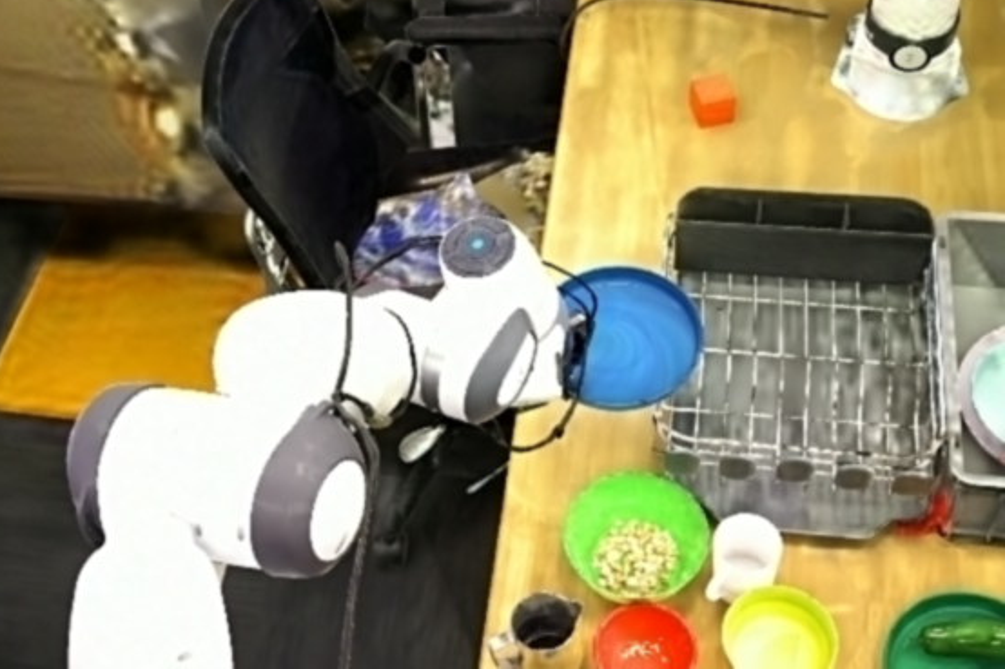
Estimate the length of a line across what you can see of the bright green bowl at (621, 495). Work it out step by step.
True size ≈ 15.0 cm
Opposite edges: (587, 486), (685, 584)
Apparent size = √((685 - 587)² + (584 - 486)²) = 139 px
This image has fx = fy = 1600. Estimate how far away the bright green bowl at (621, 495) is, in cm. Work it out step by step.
Distance = focal length × true size / apparent size = 1600 × 15.0 / 139 = 172.7 cm
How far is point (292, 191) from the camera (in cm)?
227.5
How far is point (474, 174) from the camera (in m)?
2.654
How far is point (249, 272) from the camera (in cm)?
315.2
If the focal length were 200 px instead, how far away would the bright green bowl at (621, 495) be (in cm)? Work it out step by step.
Distance = focal length × true size / apparent size = 200 × 15.0 / 139 = 21.6 cm
